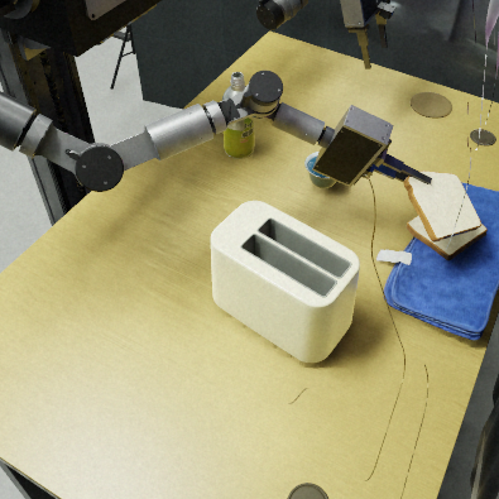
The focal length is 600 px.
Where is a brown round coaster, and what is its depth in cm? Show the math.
Pixel: (433, 101)
Opposite edges: (410, 105), (451, 105)
Size in pixels = 451 - 410 = 41 px
True size ≈ 10.1 cm
Distance from the camera = focal length * true size / size in pixels = 600 * 10.1 / 41 = 147.8 cm
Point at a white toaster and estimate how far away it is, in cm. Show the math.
Pixel: (302, 313)
Opposite edges: (211, 236), (351, 320)
Size in pixels = sqrt((351 - 211)^2 + (320 - 236)^2) = 163 px
True size ≈ 25.8 cm
Distance from the camera = focal length * true size / size in pixels = 600 * 25.8 / 163 = 95.0 cm
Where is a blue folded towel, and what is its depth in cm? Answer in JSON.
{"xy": [422, 292], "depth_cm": 103.3}
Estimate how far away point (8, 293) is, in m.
1.035
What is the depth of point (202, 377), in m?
0.939
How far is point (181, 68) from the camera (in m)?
2.478
